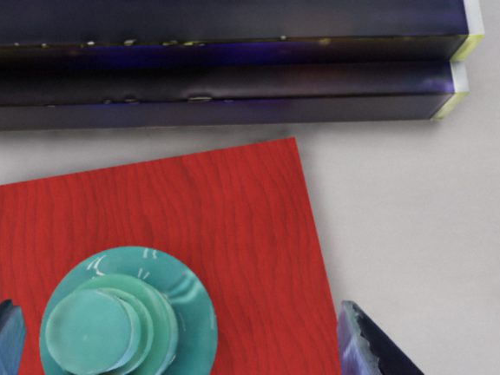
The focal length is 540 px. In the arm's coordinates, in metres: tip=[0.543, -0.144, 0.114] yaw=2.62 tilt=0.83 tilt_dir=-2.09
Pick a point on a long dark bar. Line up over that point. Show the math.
Long dark bar: at (90, 101)
Where the gripper would land: (177, 320)
Gap right in the image ≈ -0.040 m
Gap up in the image ≈ 0.087 m
Image right, in the arm's axes = (cos(yaw), sin(yaw)) = (cos(2.62), sin(2.62)) = (-0.867, 0.498)
Image up, in the arm's axes = (-sin(yaw), cos(yaw)) = (-0.498, -0.867)
Move = gap right × image right + gap up × image up = -0.040 × (-0.867, 0.498) + 0.087 × (-0.498, -0.867) = (-0.009, -0.095) m
New position = tip + move = (0.543, -0.144) + (-0.009, -0.095) = (0.534, -0.239) m
Length of the move = √((-0.009)² + (-0.095)²) = 0.095 m
Lined up already (within 0.02 m)? 0.095 ≥ 0.02, so no
